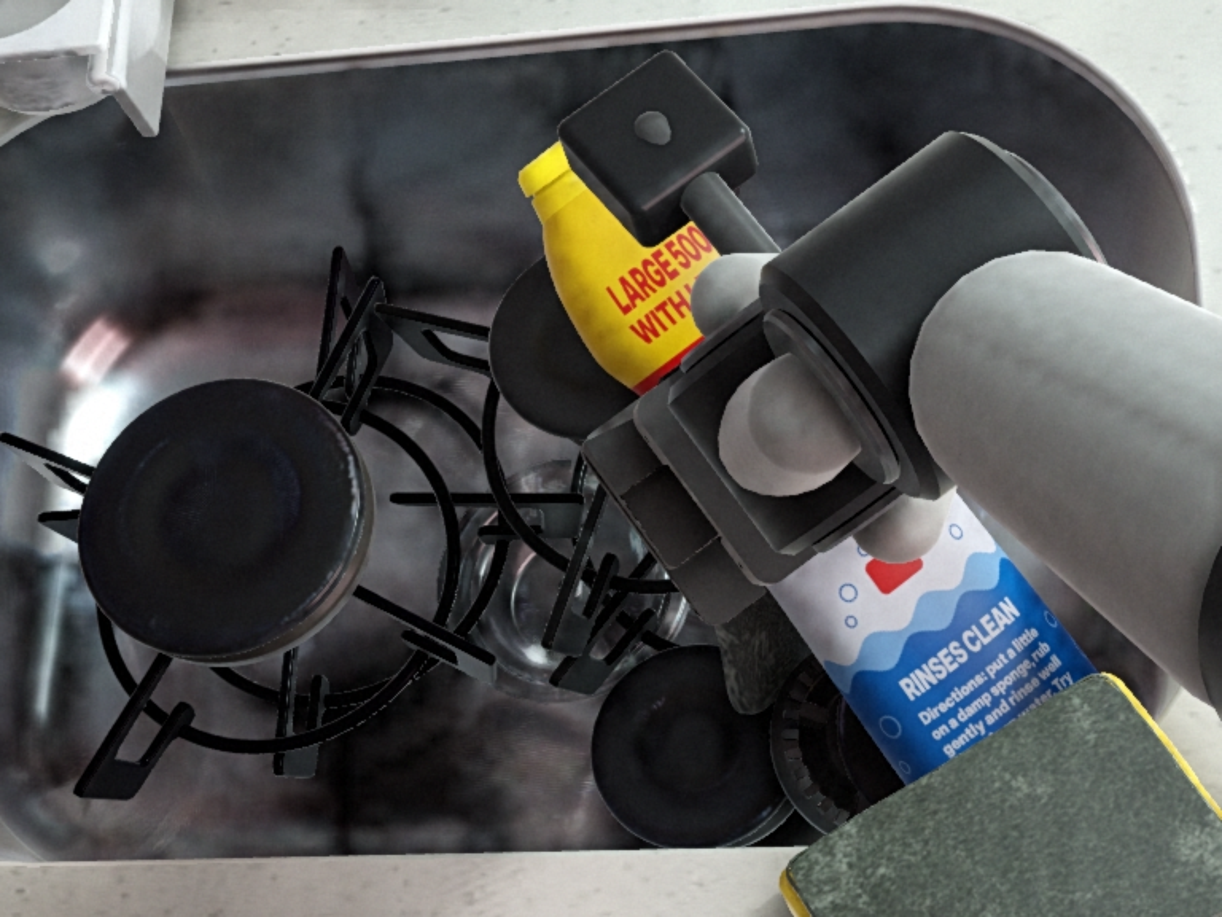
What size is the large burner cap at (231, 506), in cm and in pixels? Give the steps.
Real span ~ 10.1 cm
Endpoints: (114, 624), (328, 410)
Apparent span = sqrt((328 - 114)**2 + (624 - 410)**2) = 303 px
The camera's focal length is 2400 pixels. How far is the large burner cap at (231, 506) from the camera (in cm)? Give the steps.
Distance = focal length * real span / apparent span = 2400 * 10.1 / 303 = 80.0 cm
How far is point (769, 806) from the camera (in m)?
0.812
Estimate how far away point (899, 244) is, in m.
0.502
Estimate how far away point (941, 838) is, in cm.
66.3
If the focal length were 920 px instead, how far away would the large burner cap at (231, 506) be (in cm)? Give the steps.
Distance = focal length * real span / apparent span = 920 * 10.1 / 303 = 30.7 cm
